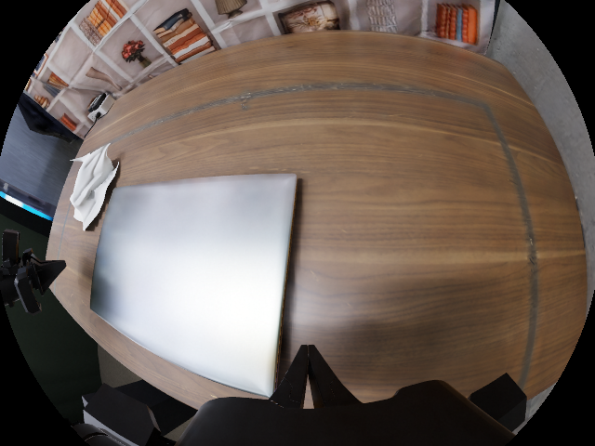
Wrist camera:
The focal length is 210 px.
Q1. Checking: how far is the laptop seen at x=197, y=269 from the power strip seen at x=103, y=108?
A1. 83.7 centimeters

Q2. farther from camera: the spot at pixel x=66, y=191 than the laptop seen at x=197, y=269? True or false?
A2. True

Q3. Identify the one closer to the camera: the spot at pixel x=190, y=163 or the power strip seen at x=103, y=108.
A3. The spot at pixel x=190, y=163

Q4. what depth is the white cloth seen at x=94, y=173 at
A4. 28.7 centimeters

